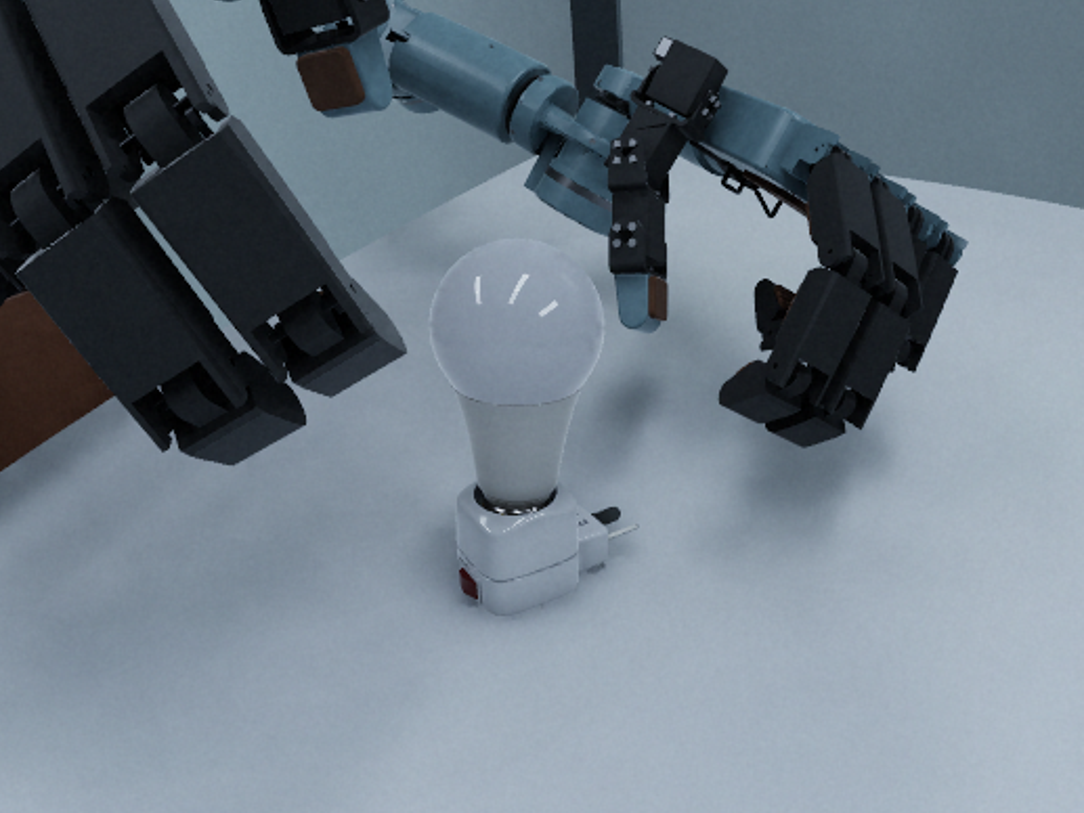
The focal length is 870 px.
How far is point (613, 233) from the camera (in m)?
0.356
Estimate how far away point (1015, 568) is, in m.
0.316
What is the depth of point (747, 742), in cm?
26.5
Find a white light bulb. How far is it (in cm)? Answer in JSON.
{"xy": [497, 363], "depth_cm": 27.4}
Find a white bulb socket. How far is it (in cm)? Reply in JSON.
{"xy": [548, 566], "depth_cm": 32.8}
